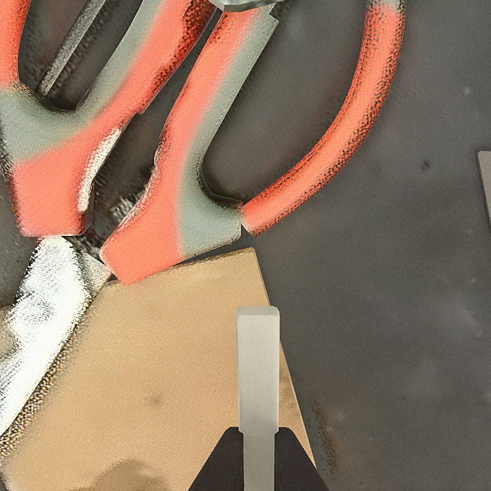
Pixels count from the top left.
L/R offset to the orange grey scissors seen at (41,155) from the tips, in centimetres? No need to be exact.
Left by 5 centimetres
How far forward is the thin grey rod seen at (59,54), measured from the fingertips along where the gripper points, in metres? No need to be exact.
0.05 metres
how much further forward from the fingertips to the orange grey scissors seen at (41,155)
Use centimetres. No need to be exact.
5 centimetres
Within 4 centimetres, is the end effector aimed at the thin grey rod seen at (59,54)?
No
